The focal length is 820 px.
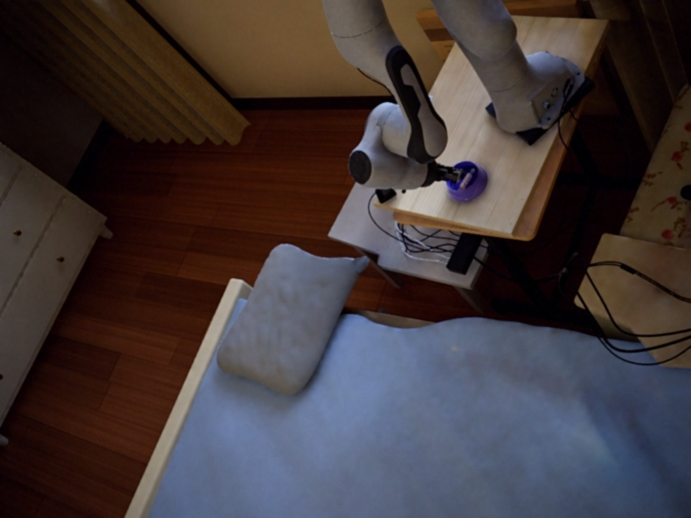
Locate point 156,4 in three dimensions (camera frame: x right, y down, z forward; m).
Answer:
(-0.730, -0.986, 3.192)

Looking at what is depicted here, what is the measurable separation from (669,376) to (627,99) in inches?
46.35

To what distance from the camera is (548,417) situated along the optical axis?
1.859 metres

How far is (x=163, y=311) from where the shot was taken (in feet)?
11.055

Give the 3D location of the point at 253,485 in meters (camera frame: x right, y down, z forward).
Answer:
(-0.243, 0.600, 2.180)

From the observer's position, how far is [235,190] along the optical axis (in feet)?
11.483

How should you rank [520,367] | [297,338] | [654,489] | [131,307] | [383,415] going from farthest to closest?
[131,307], [297,338], [383,415], [520,367], [654,489]

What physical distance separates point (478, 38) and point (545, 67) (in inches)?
12.19

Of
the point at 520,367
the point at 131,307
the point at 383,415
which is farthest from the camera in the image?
the point at 131,307

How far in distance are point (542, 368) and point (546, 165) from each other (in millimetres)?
473

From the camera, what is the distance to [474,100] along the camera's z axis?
2091 millimetres

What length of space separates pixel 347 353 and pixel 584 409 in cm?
66.7

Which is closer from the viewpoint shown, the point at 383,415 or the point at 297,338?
the point at 383,415

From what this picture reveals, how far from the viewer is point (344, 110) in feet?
11.123

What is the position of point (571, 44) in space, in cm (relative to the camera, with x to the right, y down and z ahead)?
(55.4, -52.4, 201.7)

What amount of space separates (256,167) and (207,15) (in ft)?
2.199

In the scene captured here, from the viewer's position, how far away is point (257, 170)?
11.454 feet

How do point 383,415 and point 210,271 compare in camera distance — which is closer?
point 383,415

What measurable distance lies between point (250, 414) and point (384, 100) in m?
1.451

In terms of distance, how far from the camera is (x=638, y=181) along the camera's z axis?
8.069ft

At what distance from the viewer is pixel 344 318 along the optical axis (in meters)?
2.305

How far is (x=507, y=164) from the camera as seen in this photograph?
1.946 meters

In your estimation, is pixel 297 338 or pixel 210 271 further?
pixel 210 271
